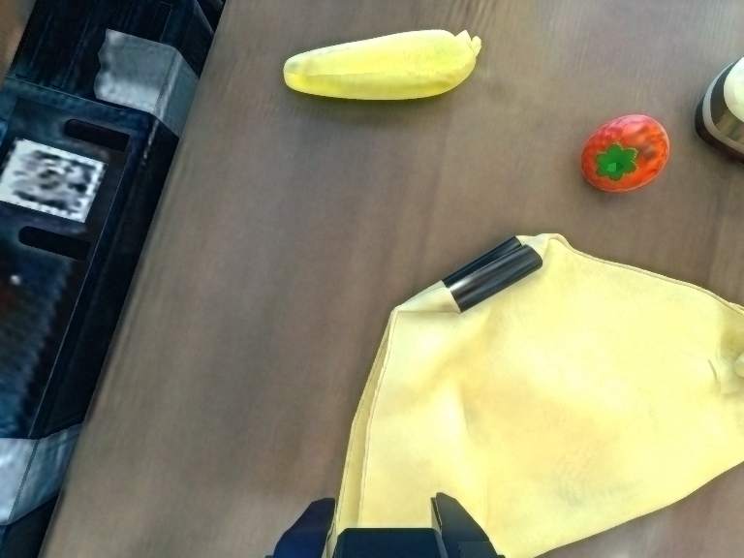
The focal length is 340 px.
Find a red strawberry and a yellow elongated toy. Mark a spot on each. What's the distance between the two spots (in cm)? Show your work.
Red strawberry: at (631, 138), depth: about 17.0 cm
Yellow elongated toy: at (346, 70), depth: about 17.6 cm
Gap across the image: about 15.0 cm
Depth gap = 17.6 - 17.0 = 0.6 cm
Distance = sqrt(gap across the image^2 + depth gap^2) = sqrt(15.0^2 + 0.6^2) = 15.0 cm
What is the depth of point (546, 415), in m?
0.176
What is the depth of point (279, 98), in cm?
20.0
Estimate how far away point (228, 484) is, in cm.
18.4
